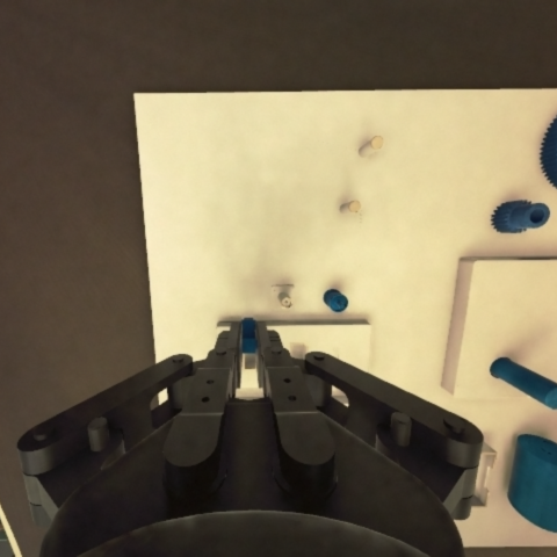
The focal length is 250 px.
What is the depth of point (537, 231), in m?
0.182
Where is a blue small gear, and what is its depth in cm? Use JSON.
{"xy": [533, 216], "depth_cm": 16.7}
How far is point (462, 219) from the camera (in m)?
0.181
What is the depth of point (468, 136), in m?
0.171
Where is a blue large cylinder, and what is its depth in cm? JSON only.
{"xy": [540, 461], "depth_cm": 19.0}
